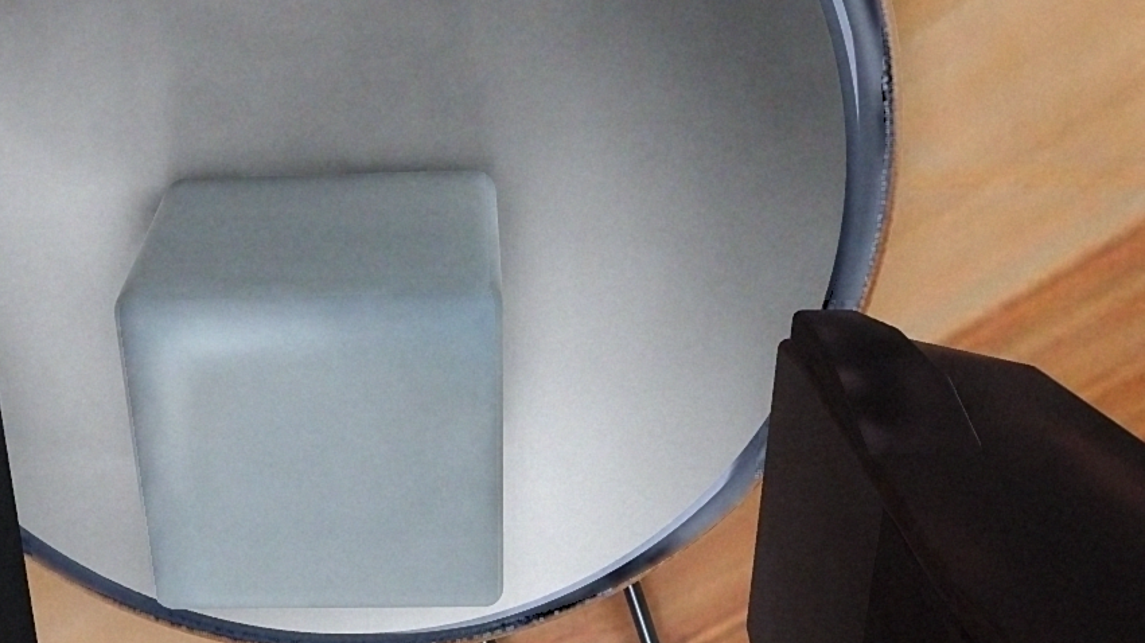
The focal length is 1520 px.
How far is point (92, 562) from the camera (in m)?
0.131
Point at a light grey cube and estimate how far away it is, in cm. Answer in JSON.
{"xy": [288, 315], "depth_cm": 9.5}
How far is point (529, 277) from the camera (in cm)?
11.9
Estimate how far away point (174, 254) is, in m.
0.100
